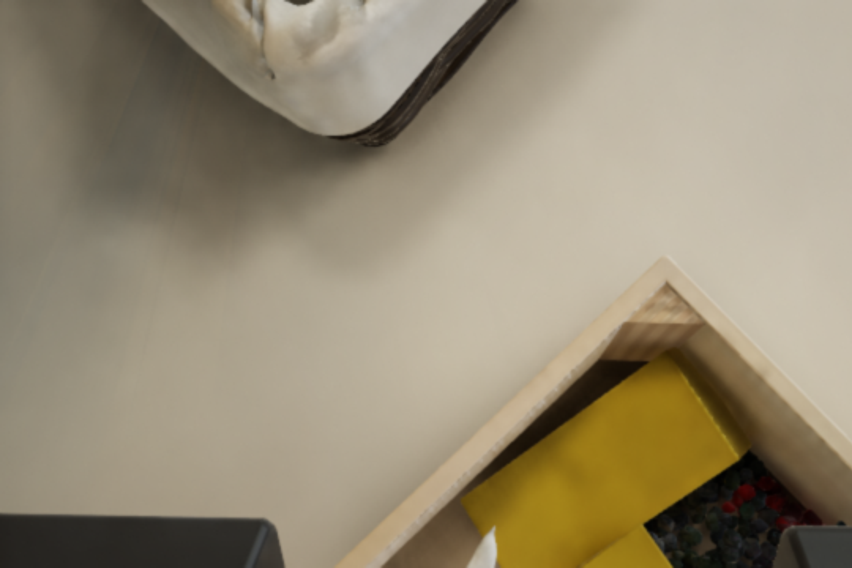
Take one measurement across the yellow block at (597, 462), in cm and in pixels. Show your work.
Real size: about 2.9 cm
Edges: (568, 420), (640, 525)
Size in the image = sqrt((640 - 568)^2 + (525 - 420)^2) = 127 px
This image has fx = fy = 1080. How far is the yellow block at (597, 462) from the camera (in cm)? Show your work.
Distance from the camera = focal length * real size / size in the image = 1080 * 2.9 / 127 = 24.7 cm
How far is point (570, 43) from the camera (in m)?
0.304
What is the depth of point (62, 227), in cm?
29.0
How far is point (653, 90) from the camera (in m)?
0.301
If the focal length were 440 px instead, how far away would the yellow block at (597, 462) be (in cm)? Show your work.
Distance from the camera = focal length * real size / size in the image = 440 * 2.9 / 127 = 10.0 cm
